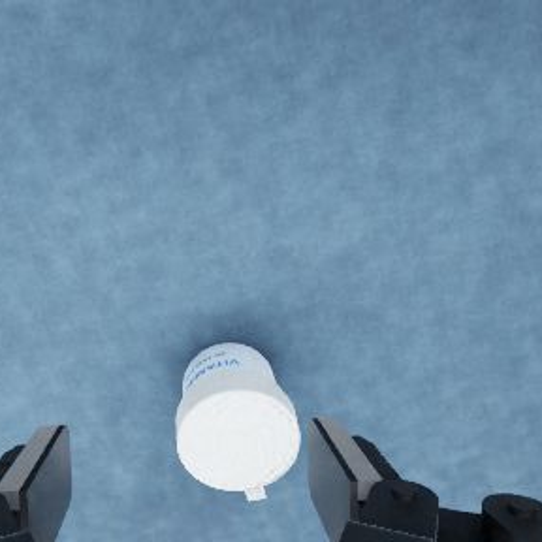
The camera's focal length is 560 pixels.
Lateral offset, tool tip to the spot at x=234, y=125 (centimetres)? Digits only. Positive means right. 2
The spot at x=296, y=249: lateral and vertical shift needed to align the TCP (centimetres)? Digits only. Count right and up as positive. (5, 5)
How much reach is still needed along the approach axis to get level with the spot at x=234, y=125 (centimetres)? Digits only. 11
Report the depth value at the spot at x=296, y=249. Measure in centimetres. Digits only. 27
